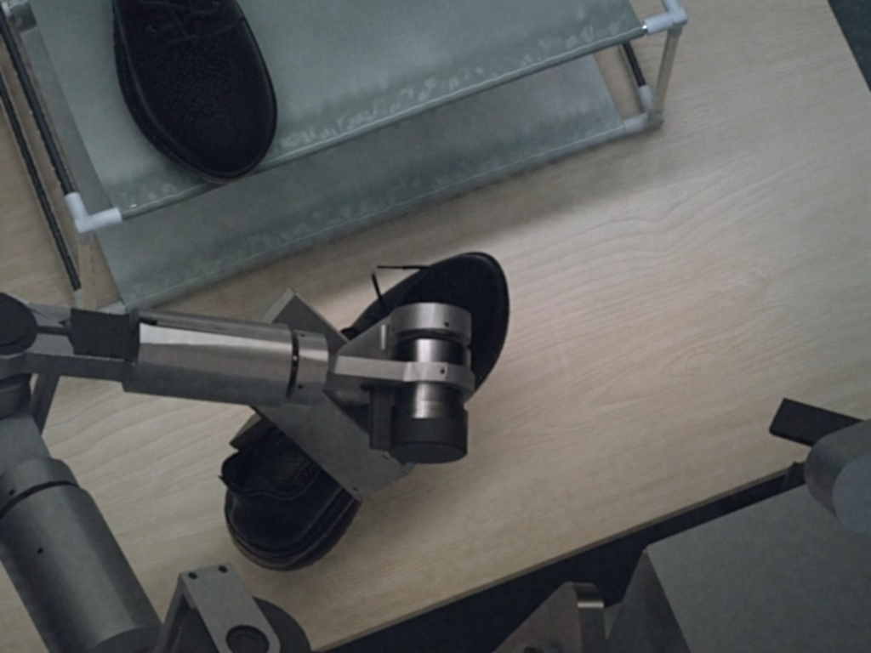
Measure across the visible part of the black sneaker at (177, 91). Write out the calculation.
Real size ≈ 10.9 cm
Opposite edges: (121, 93), (273, 88)
Size in the image = √((273 - 121)² + (93 - 88)²) = 152 px
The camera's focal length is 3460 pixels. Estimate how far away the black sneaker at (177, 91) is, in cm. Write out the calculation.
Distance from the camera = focal length · real size / size in the image = 3460 · 10.9 / 152 = 248.1 cm
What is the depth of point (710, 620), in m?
1.909
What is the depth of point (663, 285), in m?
2.650
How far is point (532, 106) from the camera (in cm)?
268.6
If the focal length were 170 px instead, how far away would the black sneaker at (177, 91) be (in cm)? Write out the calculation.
Distance from the camera = focal length · real size / size in the image = 170 · 10.9 / 152 = 12.2 cm
